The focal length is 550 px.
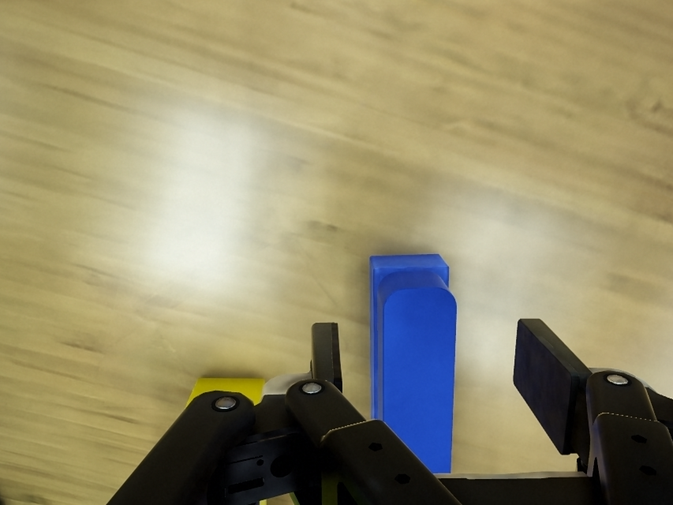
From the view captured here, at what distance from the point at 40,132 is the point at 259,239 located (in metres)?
0.10

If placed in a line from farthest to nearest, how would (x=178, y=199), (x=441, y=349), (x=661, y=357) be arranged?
(x=661, y=357)
(x=178, y=199)
(x=441, y=349)

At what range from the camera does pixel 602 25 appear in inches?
8.67

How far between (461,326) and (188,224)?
13.0cm

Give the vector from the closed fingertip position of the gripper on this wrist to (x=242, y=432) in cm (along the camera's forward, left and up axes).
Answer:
(-6.2, 4.6, -0.6)

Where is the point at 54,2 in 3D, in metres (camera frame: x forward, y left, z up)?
(0.212, 0.108, 0.096)

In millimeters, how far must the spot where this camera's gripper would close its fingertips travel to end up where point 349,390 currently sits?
98

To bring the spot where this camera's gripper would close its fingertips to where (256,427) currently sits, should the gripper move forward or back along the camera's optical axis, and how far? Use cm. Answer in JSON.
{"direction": "back", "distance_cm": 5.5}

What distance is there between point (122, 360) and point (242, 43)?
14.9cm

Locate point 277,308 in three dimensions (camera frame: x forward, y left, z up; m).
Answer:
(0.248, 0.027, -0.025)

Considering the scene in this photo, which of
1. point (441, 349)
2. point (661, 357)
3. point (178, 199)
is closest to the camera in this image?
point (441, 349)

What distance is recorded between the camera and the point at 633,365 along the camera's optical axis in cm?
26.1

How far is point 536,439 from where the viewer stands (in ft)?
0.89

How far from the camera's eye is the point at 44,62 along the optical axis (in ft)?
0.71

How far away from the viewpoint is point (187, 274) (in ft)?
0.80

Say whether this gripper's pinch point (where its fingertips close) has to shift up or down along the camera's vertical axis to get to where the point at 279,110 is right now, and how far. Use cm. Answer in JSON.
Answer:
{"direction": "up", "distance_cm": 8.8}

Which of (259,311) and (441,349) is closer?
(441,349)

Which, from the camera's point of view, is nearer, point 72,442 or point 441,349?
point 441,349

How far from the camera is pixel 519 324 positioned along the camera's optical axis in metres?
0.17

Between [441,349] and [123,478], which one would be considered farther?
[123,478]

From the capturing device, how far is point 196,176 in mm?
232

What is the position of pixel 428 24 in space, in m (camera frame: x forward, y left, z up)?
(0.218, -0.036, 0.090)

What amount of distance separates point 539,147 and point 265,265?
0.418 ft

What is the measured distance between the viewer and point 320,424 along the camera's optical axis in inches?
4.22

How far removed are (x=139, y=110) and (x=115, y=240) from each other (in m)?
0.06

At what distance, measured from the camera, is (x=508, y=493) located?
0.09 metres

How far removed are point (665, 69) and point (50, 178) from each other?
0.26 meters
